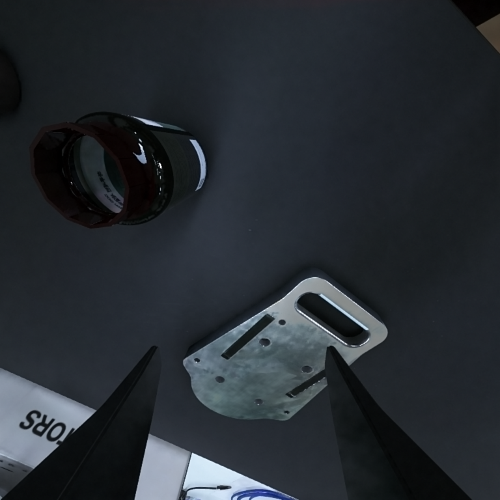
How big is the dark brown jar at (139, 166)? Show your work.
Real span ≈ 11.0 cm
Edge pixels: (31, 175), (206, 161)
Span in the image = √((206 - 31)² + (175 - 161)²) = 176 px
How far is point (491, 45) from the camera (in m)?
0.151
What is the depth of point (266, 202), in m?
0.212
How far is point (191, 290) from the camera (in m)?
0.268
